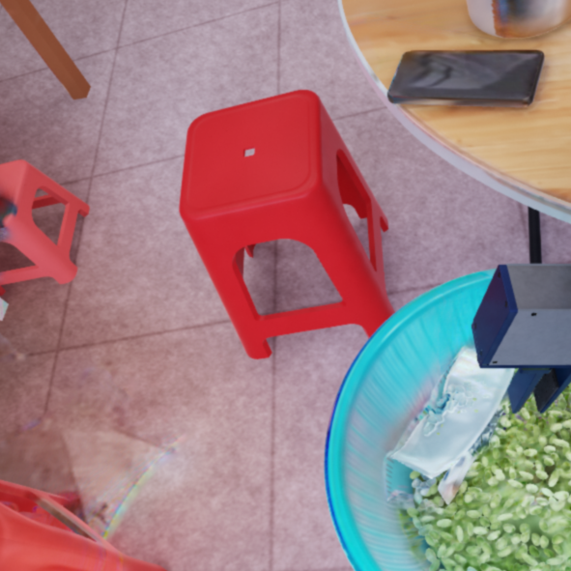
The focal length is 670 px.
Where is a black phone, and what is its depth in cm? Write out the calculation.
Location: (440, 69)
Opposite edges: (392, 78), (540, 78)
Apparent size = 540 - 392 = 148 px
Real size ≈ 16.1 cm
Depth = focal length × real size / apparent size = 670 × 16.1 / 148 = 72.9 cm
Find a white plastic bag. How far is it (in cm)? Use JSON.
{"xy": [451, 436], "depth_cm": 79.7}
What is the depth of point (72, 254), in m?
1.880
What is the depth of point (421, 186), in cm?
164.2
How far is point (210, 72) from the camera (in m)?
2.096
